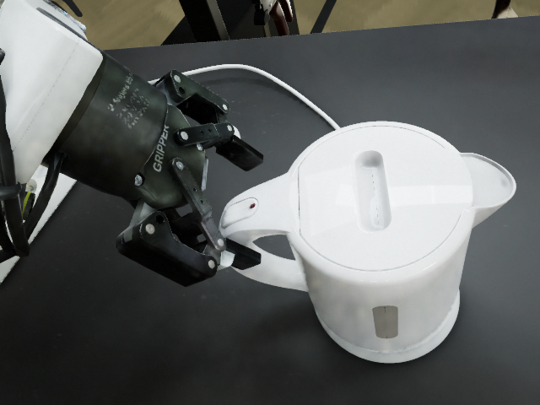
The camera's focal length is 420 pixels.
I need to know if the power cord located at x=322, y=115 is closer than 400 millimetres to the camera. Write 1 for yes and 0 for no.
0
The surface at x=154, y=383 is it farther from camera than the white kettle located at x=336, y=203? Write 1 for yes and 0 for no.
1
Can you tell how much farther the camera is from the surface at x=299, y=126 than from the surface at x=445, y=259? Say it as you would aloud.
three hundred ten millimetres
Range to the surface at x=72, y=100? Say it as you would aloud.
one hundred sixty-six millimetres
is the surface at x=67, y=384 further away than 700 millimetres from cam
Write 1 for yes and 0 for no.
0
I'd like the distance from the camera to the surface at x=507, y=149. Say it as you would aloud.
four hundred sixty-two millimetres
Length of the straight line joining the power cord located at x=322, y=115 and the surface at x=72, y=100? Say it as you would aloud.
four hundred ten millimetres
camera to the surface at x=305, y=152 distance pls
Say it as you would aloud.
two hundred ninety-nine millimetres
